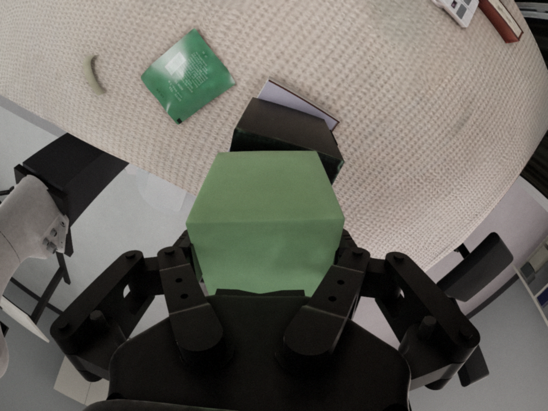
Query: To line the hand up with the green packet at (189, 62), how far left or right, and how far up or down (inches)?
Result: Left: 3.7in; up: 5.8in.
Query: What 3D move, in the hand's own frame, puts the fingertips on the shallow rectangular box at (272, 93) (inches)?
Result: Right: 0.1in; up: 3.9in; forward: 5.1in.
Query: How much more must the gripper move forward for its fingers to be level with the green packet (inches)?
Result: 5.8in.
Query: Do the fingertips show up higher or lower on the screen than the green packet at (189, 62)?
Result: Lower.
